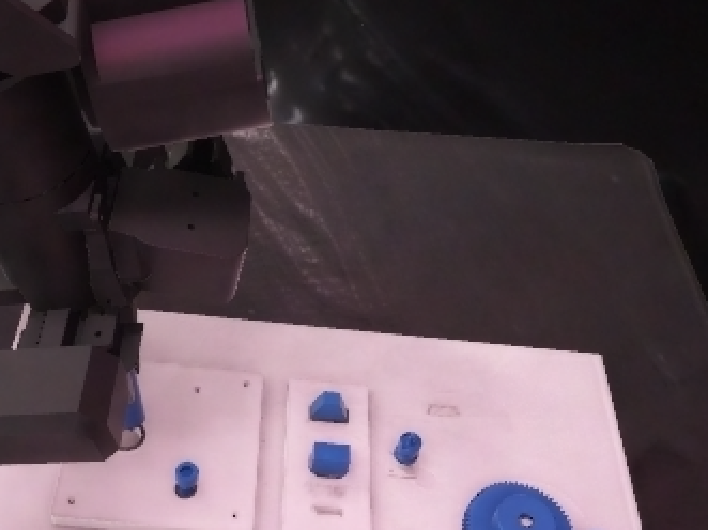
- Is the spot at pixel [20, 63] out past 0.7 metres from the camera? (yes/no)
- no
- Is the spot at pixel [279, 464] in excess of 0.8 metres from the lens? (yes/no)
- no
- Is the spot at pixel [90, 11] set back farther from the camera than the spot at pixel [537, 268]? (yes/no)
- no
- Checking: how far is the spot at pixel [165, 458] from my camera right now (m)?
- 0.491 metres
